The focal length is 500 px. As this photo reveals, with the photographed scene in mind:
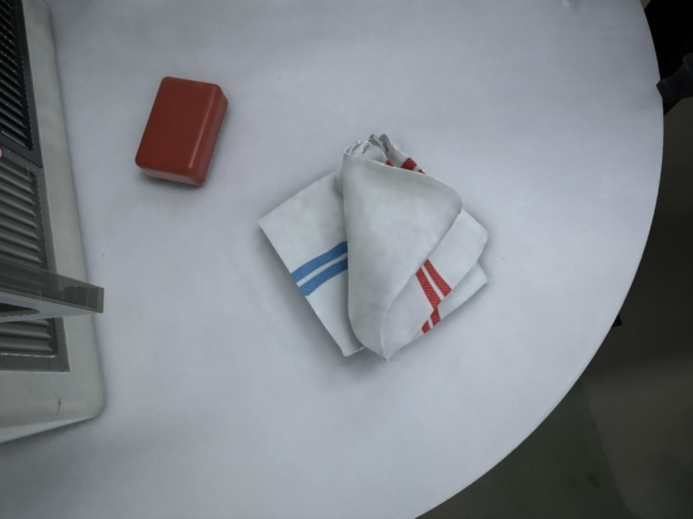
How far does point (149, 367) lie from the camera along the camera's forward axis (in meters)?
0.47

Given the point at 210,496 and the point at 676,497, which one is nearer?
the point at 210,496

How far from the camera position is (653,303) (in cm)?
115.2

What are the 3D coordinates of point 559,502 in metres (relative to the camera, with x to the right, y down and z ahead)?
(0.454, 0.519, 1.076)

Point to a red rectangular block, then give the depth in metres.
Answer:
(183, 158), 0.481 metres

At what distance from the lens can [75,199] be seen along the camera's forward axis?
0.52 metres

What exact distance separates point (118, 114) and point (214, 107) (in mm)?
123

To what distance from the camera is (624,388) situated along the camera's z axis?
1.12 meters

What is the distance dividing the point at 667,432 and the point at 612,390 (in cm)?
13.6

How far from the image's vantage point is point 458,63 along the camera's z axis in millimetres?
517

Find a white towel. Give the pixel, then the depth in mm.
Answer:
(396,267), 354 mm

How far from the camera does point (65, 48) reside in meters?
0.56

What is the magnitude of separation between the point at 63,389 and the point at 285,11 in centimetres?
43.4

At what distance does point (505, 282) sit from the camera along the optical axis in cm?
46.2

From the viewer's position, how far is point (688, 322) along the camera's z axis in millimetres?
1136

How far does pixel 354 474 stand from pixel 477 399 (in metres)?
0.12

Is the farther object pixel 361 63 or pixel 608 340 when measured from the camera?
pixel 608 340

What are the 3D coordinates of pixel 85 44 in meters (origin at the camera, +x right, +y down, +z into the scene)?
(-0.292, -0.241, 0.564)

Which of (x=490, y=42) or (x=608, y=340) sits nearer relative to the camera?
(x=490, y=42)
